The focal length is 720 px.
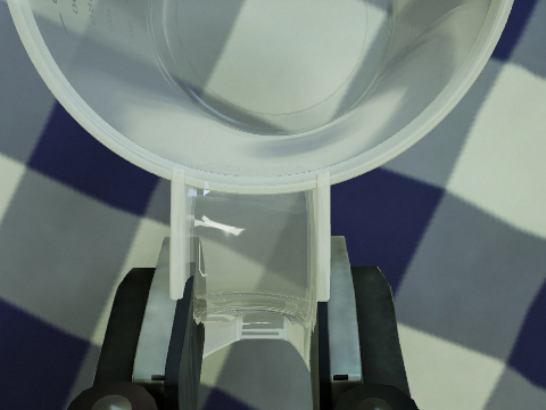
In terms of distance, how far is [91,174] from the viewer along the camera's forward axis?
0.736ft

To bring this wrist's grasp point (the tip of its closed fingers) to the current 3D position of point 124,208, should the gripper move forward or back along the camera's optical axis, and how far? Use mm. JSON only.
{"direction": "forward", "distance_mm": 84}

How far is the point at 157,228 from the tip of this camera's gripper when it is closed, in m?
0.09

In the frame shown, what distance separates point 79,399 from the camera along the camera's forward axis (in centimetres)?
10.1

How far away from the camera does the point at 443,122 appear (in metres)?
0.22

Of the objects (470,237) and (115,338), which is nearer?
(115,338)

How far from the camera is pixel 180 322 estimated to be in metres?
0.12

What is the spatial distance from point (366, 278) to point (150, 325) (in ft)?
0.13

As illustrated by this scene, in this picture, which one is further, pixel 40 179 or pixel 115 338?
pixel 40 179

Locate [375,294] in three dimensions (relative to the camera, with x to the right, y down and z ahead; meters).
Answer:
(0.018, 0.016, 0.125)

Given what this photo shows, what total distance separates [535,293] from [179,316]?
5.80 inches

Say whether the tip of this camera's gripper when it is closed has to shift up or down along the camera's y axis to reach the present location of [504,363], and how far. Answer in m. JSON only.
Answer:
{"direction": "down", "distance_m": 0.038}

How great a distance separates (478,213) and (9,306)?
15.1 centimetres

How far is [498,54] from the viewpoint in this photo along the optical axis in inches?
8.61

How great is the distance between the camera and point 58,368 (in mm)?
231

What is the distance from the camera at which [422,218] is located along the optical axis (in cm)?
22.4

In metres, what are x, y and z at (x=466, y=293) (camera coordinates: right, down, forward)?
(0.061, 0.028, 0.226)

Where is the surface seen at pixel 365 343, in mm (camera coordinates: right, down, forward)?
(15, 22, 116)

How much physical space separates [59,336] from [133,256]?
3.5 centimetres

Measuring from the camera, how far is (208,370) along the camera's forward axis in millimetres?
230

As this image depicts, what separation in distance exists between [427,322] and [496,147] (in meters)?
0.06

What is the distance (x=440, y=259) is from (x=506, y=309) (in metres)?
0.03

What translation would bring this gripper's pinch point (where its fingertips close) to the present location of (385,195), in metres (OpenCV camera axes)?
(0.038, -0.016, 0.082)

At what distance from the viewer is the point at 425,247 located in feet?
0.74
